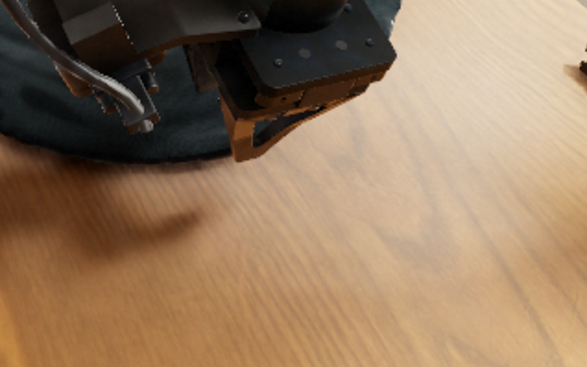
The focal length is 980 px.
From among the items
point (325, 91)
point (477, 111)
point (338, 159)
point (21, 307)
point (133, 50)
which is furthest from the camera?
point (477, 111)

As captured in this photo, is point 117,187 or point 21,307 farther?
point 117,187

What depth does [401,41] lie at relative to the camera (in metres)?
0.652

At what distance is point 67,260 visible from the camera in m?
0.466

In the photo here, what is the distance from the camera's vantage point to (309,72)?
38.9 centimetres

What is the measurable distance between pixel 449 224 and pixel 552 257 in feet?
0.185

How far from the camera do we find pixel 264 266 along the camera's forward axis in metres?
0.476

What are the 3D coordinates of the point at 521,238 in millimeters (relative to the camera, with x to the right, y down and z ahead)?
(120, 29, 510)

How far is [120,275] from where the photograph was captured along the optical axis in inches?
18.17

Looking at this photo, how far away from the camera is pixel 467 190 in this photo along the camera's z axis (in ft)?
1.761

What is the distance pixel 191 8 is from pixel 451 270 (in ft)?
0.638

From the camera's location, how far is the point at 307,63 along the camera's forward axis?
0.391 m

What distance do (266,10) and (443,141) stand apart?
21.2 centimetres

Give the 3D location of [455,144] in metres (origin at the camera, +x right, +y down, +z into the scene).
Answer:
(0.095, -0.023, 0.569)

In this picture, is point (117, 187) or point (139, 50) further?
point (117, 187)

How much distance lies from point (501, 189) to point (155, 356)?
8.72 inches

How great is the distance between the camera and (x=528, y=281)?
0.486 m

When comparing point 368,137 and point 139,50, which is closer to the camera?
point 139,50

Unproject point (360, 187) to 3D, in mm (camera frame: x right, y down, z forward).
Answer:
(37, 2, 530)

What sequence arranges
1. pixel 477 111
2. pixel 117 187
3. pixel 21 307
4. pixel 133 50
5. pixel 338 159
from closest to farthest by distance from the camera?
pixel 133 50, pixel 21 307, pixel 117 187, pixel 338 159, pixel 477 111

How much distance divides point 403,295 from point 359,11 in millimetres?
141

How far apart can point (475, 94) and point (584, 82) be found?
0.083m

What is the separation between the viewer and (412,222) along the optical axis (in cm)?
51.2
